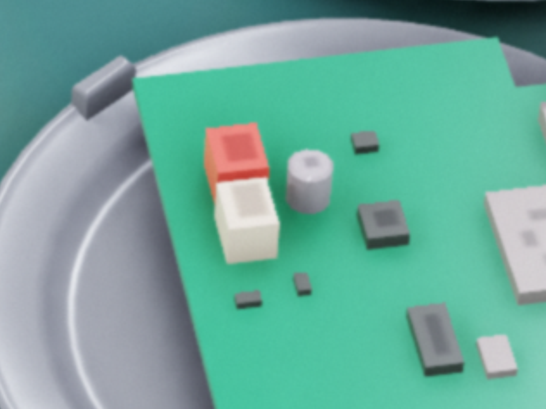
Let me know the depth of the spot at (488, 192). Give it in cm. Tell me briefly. The range from the camera to the spot at (488, 192) is 41.9 cm.
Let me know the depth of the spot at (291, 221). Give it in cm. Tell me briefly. The range from the camera to the spot at (291, 221) is 41.7 cm.
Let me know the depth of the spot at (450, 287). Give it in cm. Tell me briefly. The range from the camera to the spot at (450, 287) is 41.2 cm.
